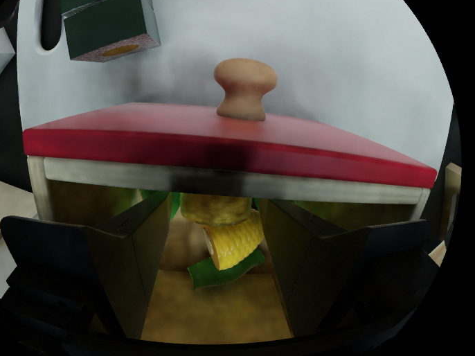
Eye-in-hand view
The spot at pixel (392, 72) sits 15.0 centimeters from the gripper's fingertips.
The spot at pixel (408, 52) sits 17.5 centimeters from the gripper's fingertips.
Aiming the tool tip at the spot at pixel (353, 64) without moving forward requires 8.7 centimeters right and 7.7 centimeters up.
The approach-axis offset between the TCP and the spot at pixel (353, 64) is 2.8 centimeters.
